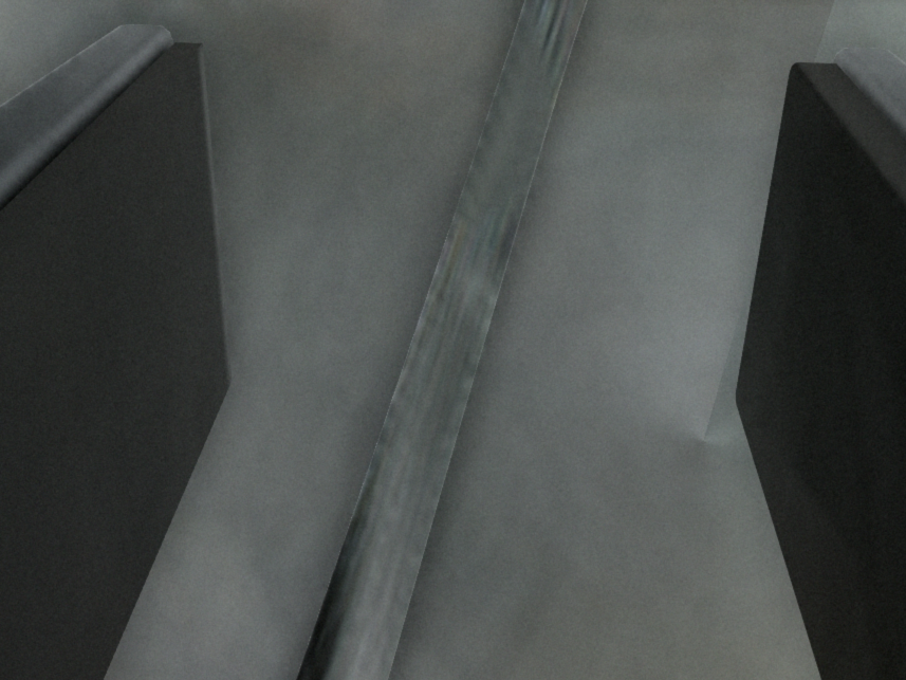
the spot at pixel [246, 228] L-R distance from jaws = left by 3 cm
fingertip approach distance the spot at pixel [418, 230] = 4 cm
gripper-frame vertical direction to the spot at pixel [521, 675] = down
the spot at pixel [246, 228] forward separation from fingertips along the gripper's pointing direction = 3 cm
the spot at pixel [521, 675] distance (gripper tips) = 6 cm
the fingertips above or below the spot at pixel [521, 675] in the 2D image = above
